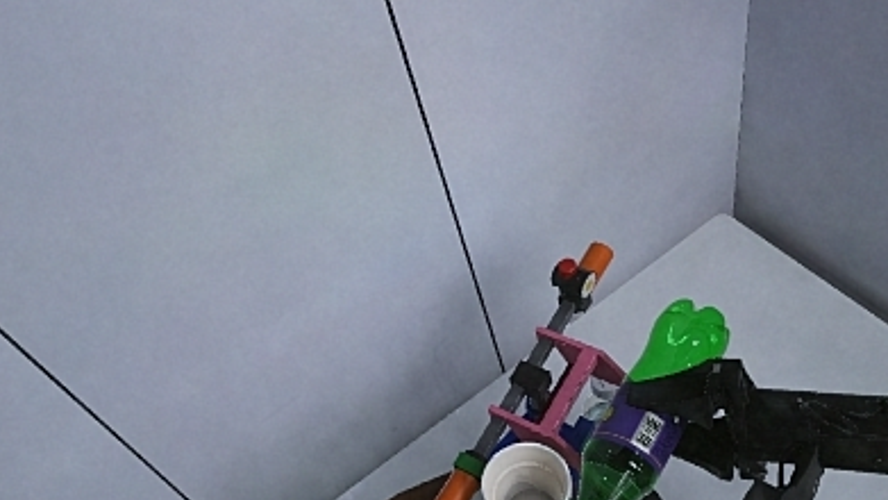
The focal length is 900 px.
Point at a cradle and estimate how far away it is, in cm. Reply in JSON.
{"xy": [589, 355], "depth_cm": 81.9}
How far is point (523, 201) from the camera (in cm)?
98.8
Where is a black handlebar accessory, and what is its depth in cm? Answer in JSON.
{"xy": [568, 271], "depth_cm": 83.5}
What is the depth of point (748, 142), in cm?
114.2
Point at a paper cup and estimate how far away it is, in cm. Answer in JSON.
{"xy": [546, 478], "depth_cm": 79.3}
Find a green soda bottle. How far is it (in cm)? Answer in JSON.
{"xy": [614, 473], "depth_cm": 70.7}
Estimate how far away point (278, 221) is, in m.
0.811
